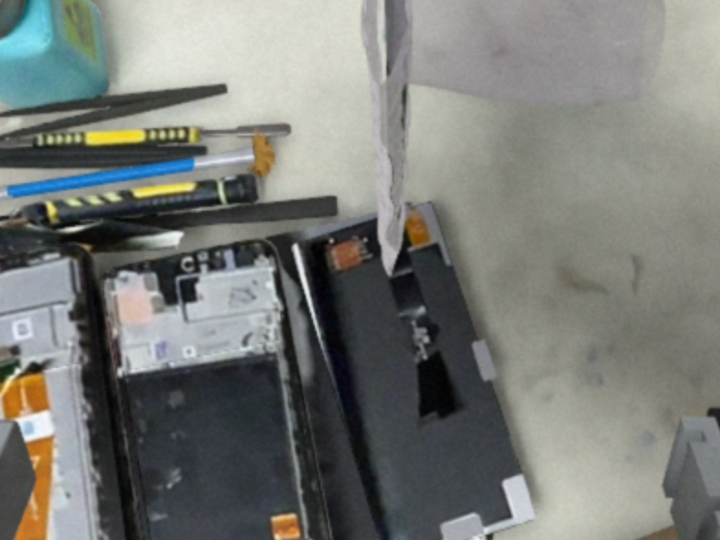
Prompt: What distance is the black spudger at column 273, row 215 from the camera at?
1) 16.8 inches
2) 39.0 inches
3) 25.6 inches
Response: 1

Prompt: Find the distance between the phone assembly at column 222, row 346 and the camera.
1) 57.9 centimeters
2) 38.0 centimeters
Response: 2

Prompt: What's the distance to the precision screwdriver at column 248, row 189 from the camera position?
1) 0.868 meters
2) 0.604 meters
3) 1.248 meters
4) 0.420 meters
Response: 4

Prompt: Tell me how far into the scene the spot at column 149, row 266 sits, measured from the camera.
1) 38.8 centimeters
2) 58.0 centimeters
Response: 1

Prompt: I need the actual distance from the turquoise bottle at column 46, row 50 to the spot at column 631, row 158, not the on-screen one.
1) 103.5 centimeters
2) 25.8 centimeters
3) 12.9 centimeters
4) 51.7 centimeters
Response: 2

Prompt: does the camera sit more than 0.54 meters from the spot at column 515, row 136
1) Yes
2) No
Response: 2

